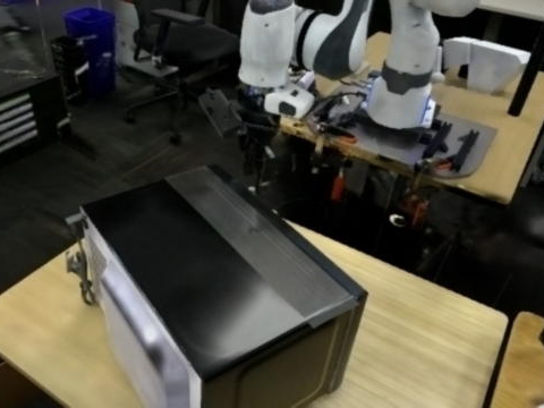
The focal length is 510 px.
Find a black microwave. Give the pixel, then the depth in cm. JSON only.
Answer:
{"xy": [206, 329], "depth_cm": 70.4}

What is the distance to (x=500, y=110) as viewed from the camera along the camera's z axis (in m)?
1.57

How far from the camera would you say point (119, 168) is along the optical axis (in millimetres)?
2638

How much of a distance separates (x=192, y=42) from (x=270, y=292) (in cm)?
215.2

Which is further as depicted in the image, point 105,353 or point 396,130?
point 396,130

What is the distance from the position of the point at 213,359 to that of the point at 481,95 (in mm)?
1342

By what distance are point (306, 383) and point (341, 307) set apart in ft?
0.54

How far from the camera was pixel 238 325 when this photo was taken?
0.71 meters

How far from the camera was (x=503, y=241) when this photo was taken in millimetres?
2418

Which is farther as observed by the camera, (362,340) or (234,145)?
(234,145)

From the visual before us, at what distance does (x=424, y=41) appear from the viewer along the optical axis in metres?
1.19

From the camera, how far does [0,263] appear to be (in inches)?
79.55

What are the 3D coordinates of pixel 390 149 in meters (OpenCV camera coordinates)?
(0.298, -0.139, 1.309)

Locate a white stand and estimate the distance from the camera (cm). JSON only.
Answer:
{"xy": [496, 62], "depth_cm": 160.9}

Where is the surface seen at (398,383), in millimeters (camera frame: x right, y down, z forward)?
(235, 336, 971)

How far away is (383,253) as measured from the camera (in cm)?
196.8

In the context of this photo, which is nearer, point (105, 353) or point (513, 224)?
point (105, 353)

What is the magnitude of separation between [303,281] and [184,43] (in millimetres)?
2119

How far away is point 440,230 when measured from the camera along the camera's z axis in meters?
2.11
